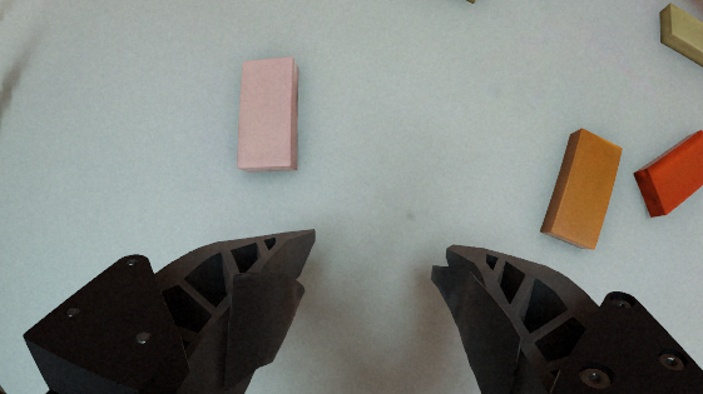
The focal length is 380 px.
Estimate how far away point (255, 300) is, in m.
0.071
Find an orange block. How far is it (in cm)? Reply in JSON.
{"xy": [574, 193], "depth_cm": 16.7}
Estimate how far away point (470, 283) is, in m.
0.086
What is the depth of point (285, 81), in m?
0.177
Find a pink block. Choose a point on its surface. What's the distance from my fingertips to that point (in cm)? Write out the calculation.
Where the fingertips would meet: pixel (377, 261), depth: about 12.1 cm
Pink block: pixel (277, 101), depth: about 17.5 cm
Forward = object depth - fingertip depth = 17.5 - 12.1 = 5.4 cm
Right of the fingertips: about -5.0 cm
Down from the fingertips: about -6.1 cm
Distance = sqrt(forward^2 + right^2 + down^2) = sqrt(5.4^2 + (-5.0)^2 + (-6.1)^2) = 9.6 cm
